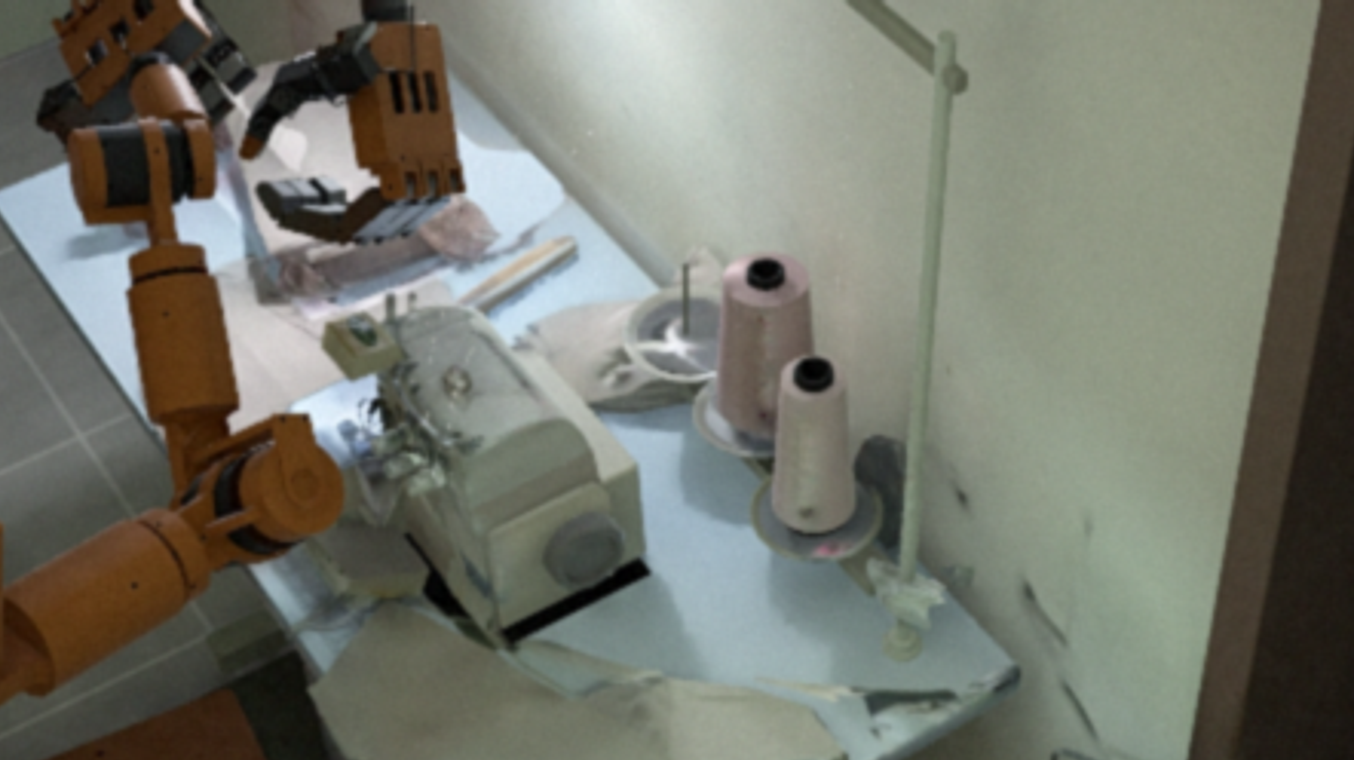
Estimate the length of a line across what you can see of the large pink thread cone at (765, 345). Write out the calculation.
Physical size ≈ 17.3 cm
Edge pixels: (765, 251), (765, 434)
Apparent size = 434 − 251 = 183 px
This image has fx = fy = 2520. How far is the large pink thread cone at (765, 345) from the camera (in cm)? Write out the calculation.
Depth = focal length × physical size ÷ apparent size = 2520 × 17.3 ÷ 183 = 238.2 cm
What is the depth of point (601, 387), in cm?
251.8
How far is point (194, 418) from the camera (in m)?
1.971
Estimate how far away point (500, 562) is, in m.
2.265
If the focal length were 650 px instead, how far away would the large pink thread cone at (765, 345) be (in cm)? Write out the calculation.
Depth = focal length × physical size ÷ apparent size = 650 × 17.3 ÷ 183 = 61.4 cm
